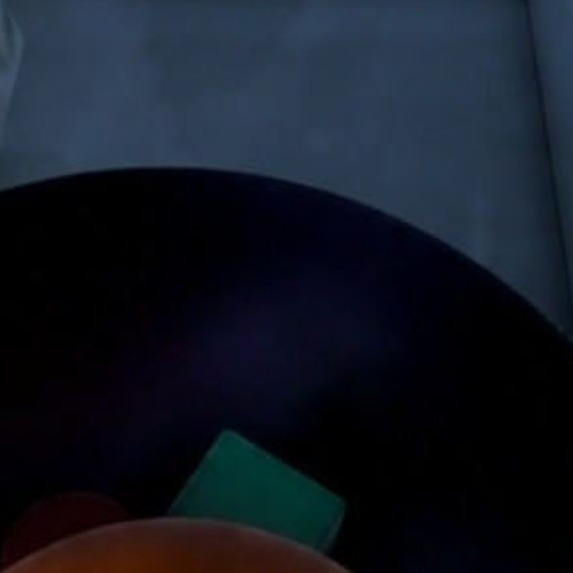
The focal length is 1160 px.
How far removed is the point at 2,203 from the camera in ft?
0.674

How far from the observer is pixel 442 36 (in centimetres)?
31.5

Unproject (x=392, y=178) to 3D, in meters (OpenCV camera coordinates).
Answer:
(0.026, -0.027, 0.291)

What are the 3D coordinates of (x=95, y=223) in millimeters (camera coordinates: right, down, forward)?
(-36, -12, 218)

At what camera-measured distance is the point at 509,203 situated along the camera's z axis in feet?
0.948

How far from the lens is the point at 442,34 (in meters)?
0.315

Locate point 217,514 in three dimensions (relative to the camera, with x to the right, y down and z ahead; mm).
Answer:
(-12, 40, 202)

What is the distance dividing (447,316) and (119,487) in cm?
8.0

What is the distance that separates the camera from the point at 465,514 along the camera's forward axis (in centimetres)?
22.8

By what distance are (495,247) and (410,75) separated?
0.055 metres

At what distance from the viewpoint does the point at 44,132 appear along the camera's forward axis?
0.957 ft

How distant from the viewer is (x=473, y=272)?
0.203 metres

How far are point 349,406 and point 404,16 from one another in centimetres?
12.8

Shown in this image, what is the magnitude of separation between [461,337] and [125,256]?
0.066m

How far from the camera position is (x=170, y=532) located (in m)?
0.129

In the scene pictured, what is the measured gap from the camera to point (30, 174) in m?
0.285
